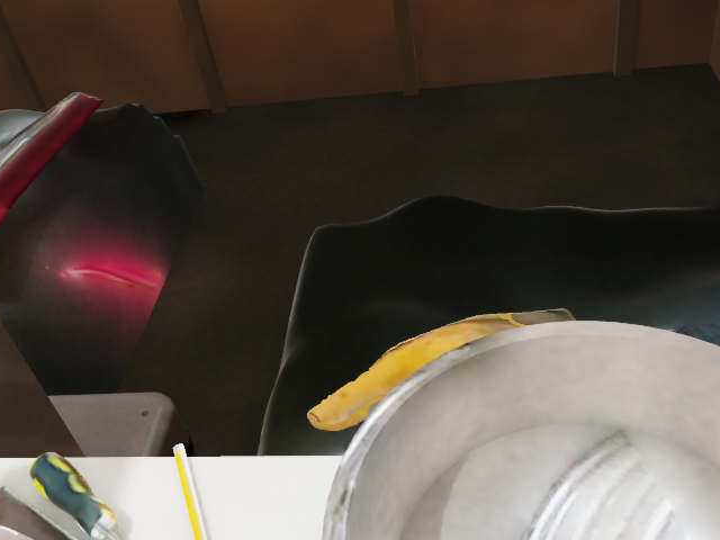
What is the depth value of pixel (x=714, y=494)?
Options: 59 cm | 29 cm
59 cm
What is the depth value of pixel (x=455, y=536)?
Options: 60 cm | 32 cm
60 cm
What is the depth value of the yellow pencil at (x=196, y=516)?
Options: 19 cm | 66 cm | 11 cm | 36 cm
66 cm
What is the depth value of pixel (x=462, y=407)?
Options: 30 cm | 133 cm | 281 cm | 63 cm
63 cm
